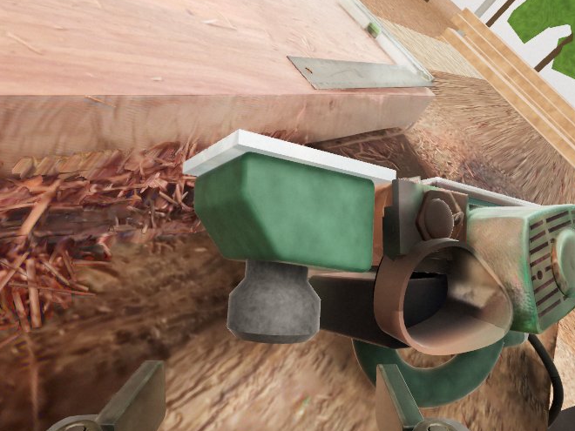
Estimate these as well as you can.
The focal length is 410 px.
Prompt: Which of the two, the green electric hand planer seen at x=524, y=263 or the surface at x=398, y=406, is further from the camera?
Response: green electric hand planer seen at x=524, y=263

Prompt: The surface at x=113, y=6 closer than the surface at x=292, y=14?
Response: yes

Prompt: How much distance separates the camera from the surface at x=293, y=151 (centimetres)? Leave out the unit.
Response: 21

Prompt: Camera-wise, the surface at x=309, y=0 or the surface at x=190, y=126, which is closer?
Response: surface at x=190, y=126

